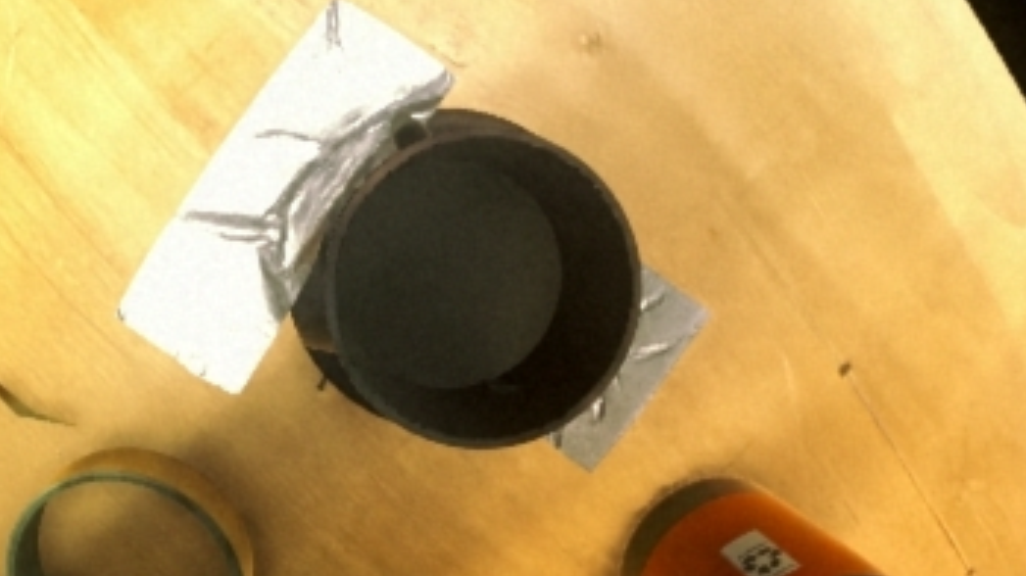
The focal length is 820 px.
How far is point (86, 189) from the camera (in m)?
0.243
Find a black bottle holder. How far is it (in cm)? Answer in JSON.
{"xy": [504, 310], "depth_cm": 26.3}
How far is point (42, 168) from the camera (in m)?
0.239
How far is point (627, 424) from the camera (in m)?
0.280
